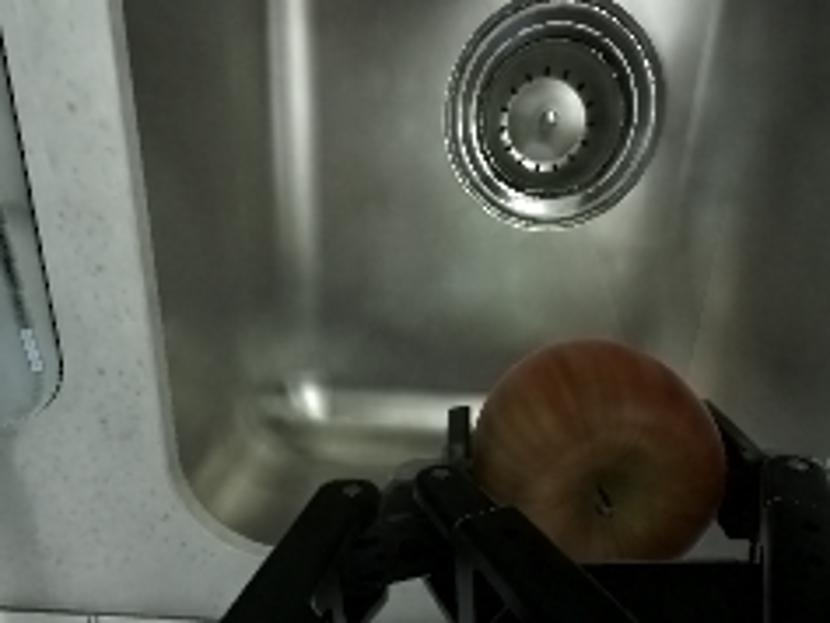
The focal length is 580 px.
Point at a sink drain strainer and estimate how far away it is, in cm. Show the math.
Position in the image: (569, 99)
Edges: (479, 115), (623, 115)
Span in the image = 623 − 479 = 144 px
True span ≈ 8.1 cm
Depth = focal length × true span ÷ span in the image = 580 × 8.1 ÷ 144 = 32.6 cm
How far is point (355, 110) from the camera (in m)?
0.320
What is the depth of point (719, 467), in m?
0.130
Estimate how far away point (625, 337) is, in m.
0.360
